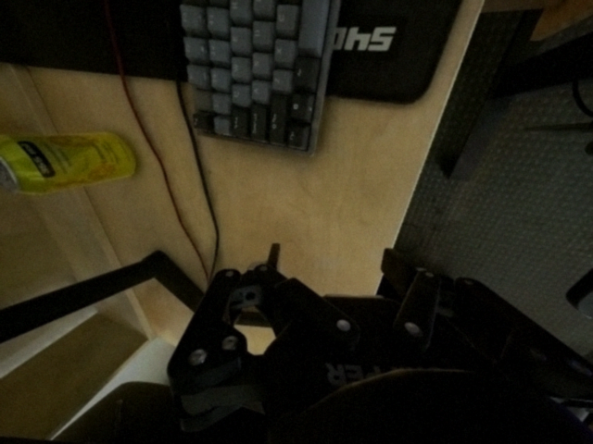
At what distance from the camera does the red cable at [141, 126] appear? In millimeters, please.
Somewhere near 261 mm.
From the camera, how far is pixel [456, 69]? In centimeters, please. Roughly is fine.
The depth is 15 cm.
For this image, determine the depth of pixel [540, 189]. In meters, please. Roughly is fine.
That's 0.73 m.
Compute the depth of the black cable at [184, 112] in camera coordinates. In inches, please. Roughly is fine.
Its depth is about 9 in.
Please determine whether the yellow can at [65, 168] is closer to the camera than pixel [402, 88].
No
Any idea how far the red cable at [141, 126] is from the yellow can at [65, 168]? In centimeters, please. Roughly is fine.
Estimated: 10 cm.
